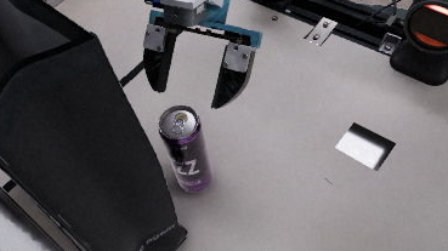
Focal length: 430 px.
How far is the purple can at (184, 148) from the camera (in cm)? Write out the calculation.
Real span ≈ 5.4 cm
Edge pixels: (167, 155), (204, 141)
Span in pixels = √((204 − 167)² + (155 − 141)²) = 40 px
Distance from the camera = focal length × real span ÷ span in pixels = 430 × 5.4 ÷ 40 = 58.0 cm
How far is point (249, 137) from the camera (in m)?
0.705
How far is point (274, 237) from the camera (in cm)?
59.9
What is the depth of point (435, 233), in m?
0.572
